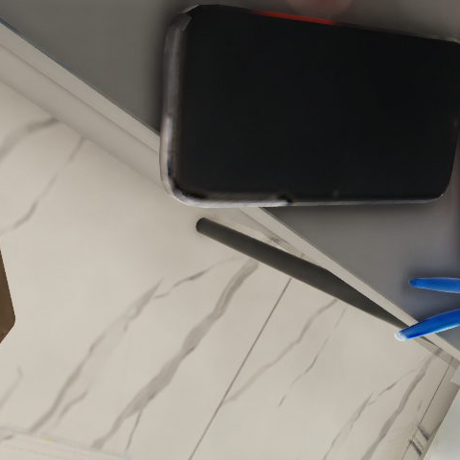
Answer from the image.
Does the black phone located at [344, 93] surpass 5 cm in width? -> yep
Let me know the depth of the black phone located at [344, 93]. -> I'd estimate 23.8 cm.
